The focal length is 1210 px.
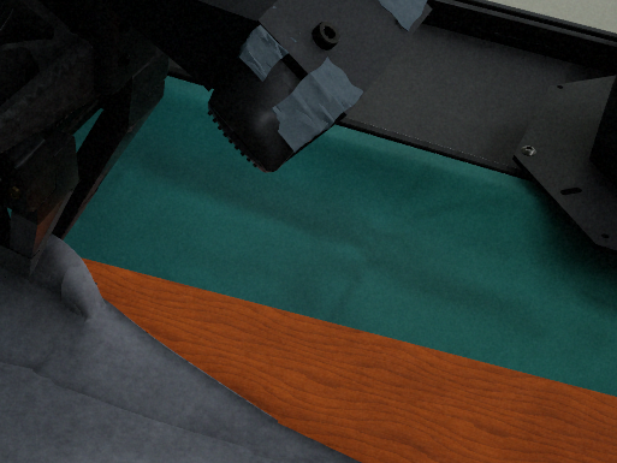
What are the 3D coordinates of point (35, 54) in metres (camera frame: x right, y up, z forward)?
(-0.077, 0.050, 0.341)

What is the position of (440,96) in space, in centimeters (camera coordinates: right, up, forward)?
(8.5, 8.7, 80.3)

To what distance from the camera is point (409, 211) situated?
695 mm

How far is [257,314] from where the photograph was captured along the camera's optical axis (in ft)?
1.583

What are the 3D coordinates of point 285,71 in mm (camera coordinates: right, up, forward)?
(-6, 39, 301)

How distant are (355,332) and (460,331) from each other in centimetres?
15.4

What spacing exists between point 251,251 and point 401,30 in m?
0.339

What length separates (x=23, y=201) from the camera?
0.358m

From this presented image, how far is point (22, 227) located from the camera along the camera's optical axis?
0.382 m

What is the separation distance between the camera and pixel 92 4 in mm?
337

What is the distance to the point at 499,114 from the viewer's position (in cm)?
79.2

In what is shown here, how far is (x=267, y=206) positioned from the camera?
690 millimetres

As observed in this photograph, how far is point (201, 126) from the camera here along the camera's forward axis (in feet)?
2.399

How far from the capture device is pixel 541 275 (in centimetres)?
66.3
